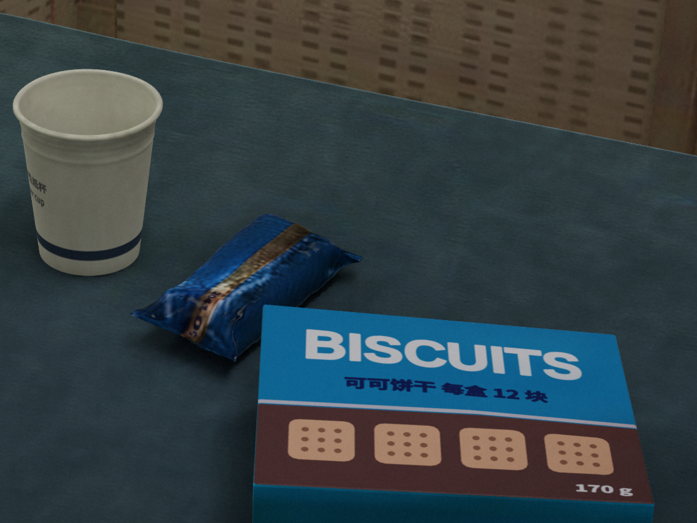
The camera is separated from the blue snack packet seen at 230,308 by 43.1 in.
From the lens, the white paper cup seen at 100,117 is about 46.5 in away.
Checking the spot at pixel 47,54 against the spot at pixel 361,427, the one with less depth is the spot at pixel 361,427.
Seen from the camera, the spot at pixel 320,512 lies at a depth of 37.1 in.
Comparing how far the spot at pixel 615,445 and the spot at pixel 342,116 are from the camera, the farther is the spot at pixel 342,116.
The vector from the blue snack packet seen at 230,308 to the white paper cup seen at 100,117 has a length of 5.8 in.
